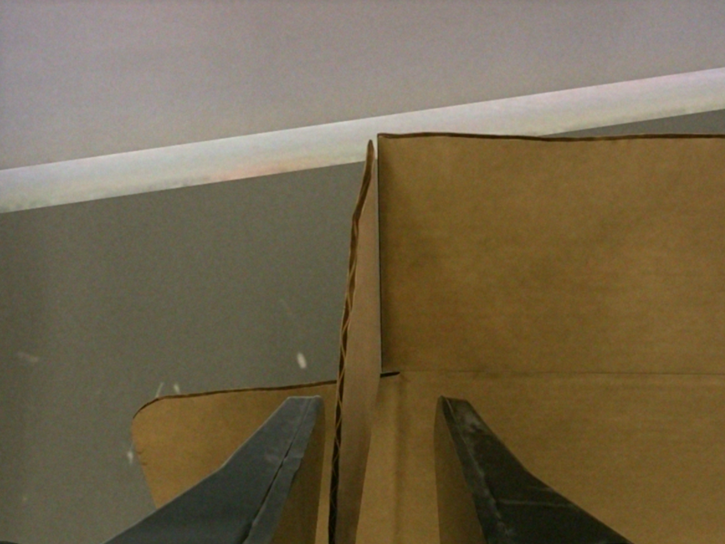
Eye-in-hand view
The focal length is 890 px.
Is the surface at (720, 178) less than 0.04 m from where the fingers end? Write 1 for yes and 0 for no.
0
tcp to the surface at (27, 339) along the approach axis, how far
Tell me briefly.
0.197 m forward.
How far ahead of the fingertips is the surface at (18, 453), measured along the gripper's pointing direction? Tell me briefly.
0.139 m forward.
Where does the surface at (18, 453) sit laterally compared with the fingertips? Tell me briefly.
0.173 m left, approximately.
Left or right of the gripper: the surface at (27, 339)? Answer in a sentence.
I'm going with left.
